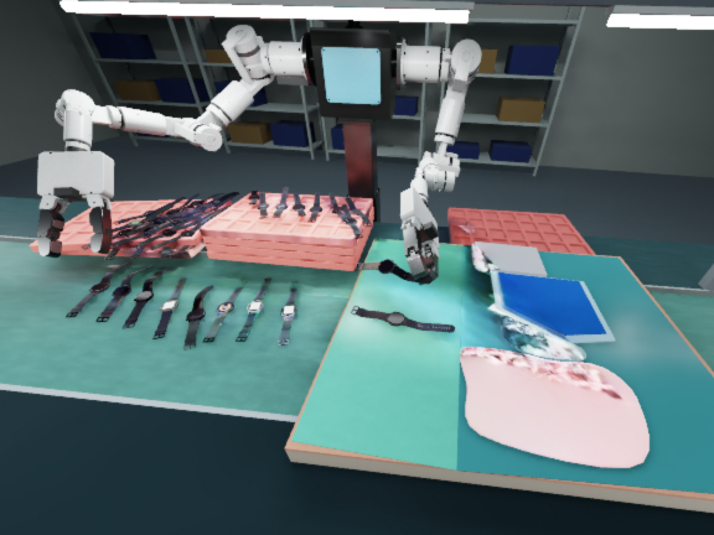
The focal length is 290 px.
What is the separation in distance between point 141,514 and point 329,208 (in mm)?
867

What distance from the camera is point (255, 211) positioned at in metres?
1.120

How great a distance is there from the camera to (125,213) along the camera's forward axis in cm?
129.2

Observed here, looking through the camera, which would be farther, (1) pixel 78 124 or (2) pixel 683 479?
(1) pixel 78 124

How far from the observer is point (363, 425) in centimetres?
51.4

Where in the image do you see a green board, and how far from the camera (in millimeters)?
(410,395), 545 millimeters

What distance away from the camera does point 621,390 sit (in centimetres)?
48.5

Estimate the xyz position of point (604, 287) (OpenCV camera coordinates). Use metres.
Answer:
(0.701, 0.058, 0.720)

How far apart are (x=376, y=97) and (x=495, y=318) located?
0.936 metres

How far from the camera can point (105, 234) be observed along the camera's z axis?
95.3cm

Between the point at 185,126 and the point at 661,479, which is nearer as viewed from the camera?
the point at 661,479

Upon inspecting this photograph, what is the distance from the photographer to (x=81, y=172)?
3.158 ft

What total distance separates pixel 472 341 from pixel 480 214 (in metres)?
0.742

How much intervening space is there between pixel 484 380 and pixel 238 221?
900 mm

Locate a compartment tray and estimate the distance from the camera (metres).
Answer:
(291, 227), 0.992 metres

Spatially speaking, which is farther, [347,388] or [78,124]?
[78,124]

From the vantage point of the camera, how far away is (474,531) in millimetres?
417

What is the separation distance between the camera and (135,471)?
0.563 metres

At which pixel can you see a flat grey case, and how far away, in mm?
[516, 260], 837 mm

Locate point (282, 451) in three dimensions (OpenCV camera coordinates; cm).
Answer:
(-12.2, 32.7, 55.2)

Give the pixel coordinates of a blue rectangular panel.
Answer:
(553,306)
